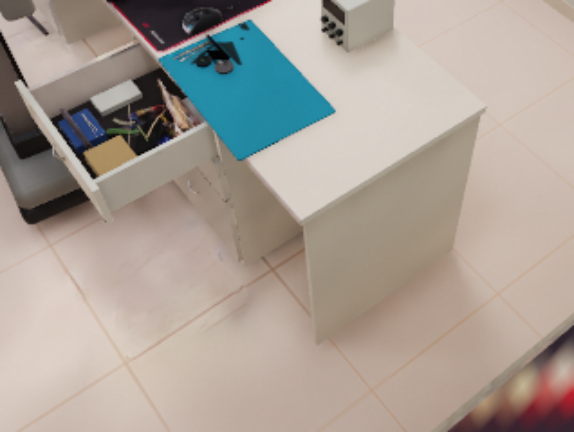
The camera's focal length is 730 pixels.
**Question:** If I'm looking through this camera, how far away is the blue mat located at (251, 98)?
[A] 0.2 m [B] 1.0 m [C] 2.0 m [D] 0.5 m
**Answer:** C

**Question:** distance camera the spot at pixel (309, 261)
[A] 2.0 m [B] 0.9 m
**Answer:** A

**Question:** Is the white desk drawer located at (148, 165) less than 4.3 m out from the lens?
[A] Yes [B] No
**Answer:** A

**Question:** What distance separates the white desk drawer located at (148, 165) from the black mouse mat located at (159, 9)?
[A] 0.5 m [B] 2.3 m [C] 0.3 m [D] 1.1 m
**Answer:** A

